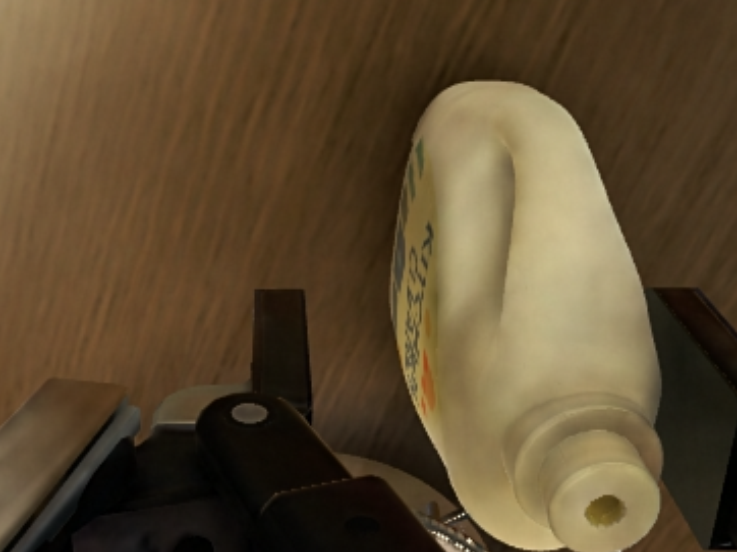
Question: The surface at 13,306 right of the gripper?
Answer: no

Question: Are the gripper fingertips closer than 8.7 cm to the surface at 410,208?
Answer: yes

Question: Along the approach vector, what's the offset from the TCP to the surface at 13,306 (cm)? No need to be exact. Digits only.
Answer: 5

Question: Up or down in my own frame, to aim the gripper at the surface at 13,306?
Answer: down

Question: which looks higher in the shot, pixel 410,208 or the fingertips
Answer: pixel 410,208

